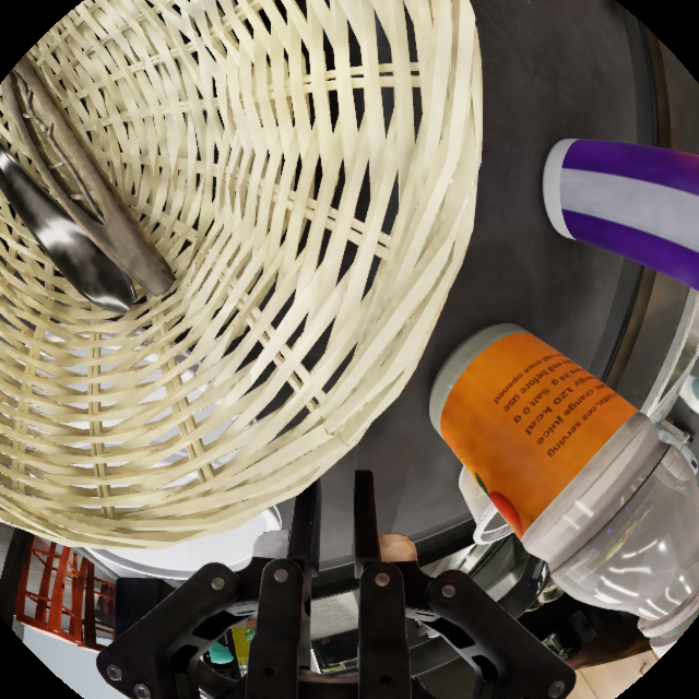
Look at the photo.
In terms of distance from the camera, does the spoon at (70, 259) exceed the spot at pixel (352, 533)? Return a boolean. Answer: false
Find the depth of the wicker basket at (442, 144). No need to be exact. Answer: 3 centimetres
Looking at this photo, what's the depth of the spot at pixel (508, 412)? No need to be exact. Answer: 9 centimetres
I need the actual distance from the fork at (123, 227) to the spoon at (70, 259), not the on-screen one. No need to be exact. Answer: 2 centimetres
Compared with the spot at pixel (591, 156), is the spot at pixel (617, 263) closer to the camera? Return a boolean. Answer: false
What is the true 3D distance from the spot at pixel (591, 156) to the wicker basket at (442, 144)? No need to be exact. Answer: 10 centimetres
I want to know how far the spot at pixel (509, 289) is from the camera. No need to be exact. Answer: 11 centimetres
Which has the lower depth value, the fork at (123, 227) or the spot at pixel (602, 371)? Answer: the fork at (123, 227)
